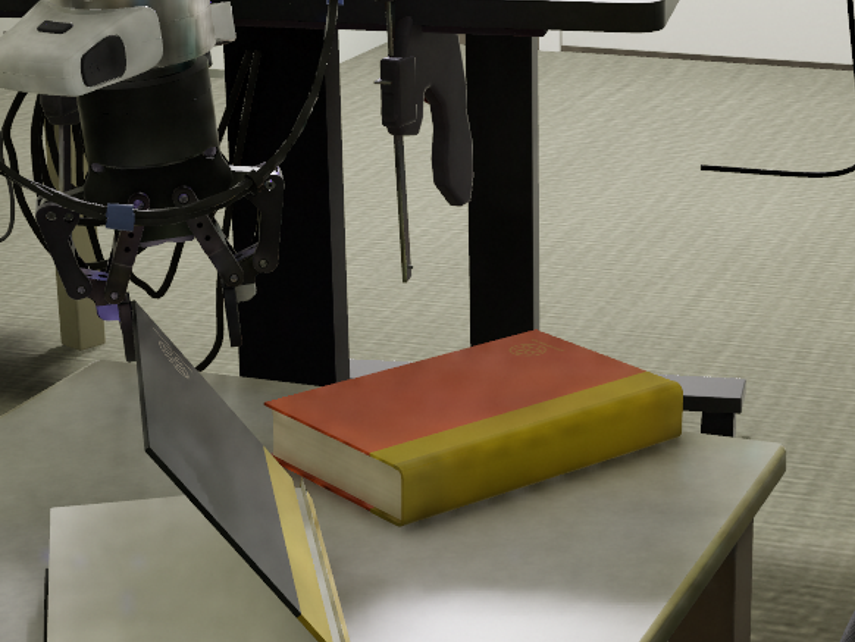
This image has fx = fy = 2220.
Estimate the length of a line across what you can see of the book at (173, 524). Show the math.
Actual size: about 15.5 cm
Edges: (50, 537), (315, 510)
Apparent size = sqrt((315 - 50)^2 + (537 - 510)^2) = 266 px
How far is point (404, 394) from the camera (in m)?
1.533
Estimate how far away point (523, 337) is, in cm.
165.0
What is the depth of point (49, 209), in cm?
124.4
